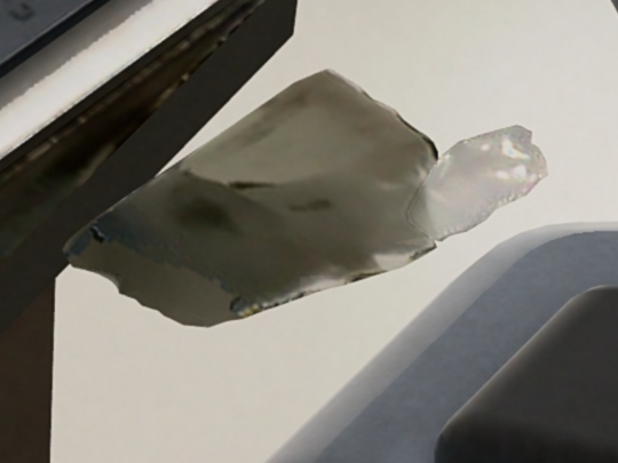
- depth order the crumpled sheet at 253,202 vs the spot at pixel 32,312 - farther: the spot at pixel 32,312
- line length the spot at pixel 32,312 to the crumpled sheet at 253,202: 0.38 metres
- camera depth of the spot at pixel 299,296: 1.35 metres
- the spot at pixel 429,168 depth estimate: 1.38 metres
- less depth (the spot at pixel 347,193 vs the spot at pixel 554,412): the spot at pixel 347,193
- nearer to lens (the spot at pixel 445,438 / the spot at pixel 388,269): the spot at pixel 388,269
